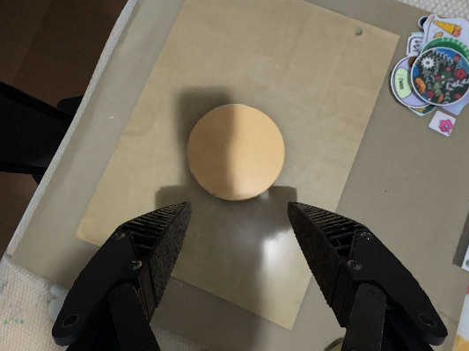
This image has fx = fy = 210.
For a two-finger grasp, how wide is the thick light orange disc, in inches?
3.6 inches

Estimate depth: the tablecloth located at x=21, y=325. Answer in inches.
8.1 inches

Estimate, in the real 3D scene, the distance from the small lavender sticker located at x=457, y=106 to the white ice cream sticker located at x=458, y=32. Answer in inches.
3.2 inches

